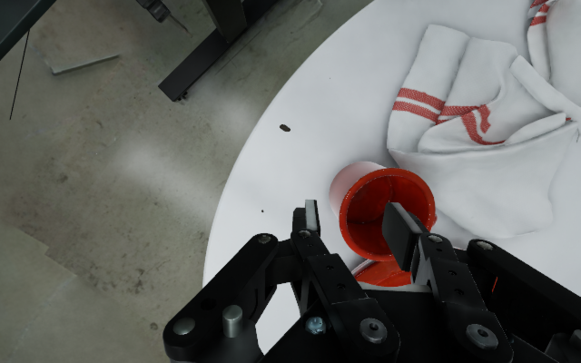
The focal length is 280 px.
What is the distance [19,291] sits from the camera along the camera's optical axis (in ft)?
3.633

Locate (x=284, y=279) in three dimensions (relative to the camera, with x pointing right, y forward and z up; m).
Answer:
(-0.002, 0.118, -0.042)

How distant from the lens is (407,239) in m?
0.131

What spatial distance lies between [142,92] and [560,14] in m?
1.057

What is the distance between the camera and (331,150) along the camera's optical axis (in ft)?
1.055

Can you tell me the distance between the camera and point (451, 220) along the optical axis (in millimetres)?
354

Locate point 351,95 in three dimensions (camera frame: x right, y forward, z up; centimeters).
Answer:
(6.8, 30.9, 9.5)

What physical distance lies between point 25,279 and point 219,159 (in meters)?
0.908

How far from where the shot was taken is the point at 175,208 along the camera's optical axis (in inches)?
42.34

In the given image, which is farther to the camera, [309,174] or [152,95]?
[152,95]

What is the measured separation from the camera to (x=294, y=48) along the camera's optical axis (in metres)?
0.974

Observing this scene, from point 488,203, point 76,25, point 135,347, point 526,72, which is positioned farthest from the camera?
point 135,347

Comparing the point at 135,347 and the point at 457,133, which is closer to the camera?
the point at 457,133

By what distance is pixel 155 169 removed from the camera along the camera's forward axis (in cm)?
103.5

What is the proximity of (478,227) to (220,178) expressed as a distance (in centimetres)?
88.5

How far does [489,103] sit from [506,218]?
14.6cm

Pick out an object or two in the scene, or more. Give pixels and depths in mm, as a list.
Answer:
- white red striped towel (467, 120): 296 mm

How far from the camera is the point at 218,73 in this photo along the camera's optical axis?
0.975 meters
